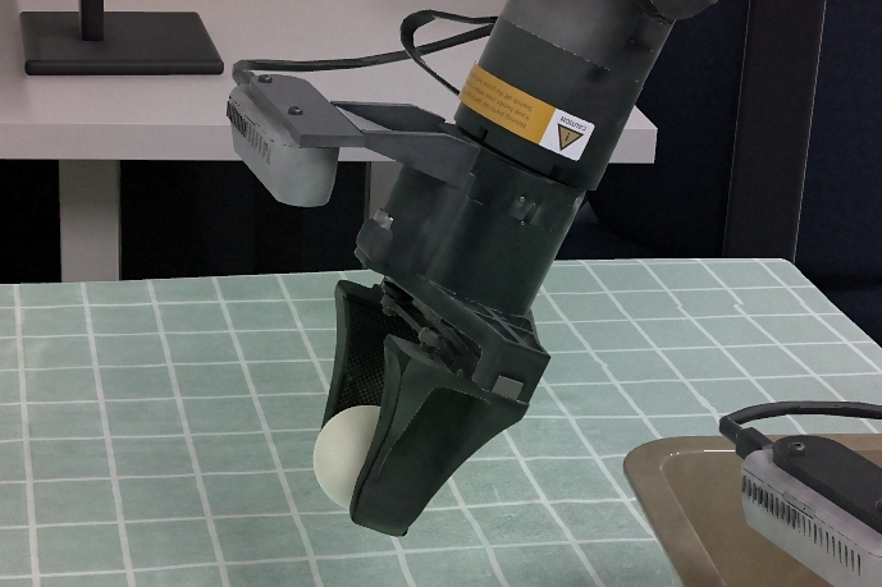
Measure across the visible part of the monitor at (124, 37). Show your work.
Physical span ≈ 16.9 cm
Opposite edges: (20, 37), (210, 37)
Apparent span = 210 - 20 = 190 px
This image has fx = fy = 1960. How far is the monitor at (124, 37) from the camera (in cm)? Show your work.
Depth = focal length * physical span / apparent span = 1960 * 16.9 / 190 = 174.3 cm
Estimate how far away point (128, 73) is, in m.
1.680
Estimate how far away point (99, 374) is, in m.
1.051
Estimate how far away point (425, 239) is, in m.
0.685
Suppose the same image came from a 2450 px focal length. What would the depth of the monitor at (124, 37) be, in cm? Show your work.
Depth = focal length * physical span / apparent span = 2450 * 16.9 / 190 = 217.9 cm
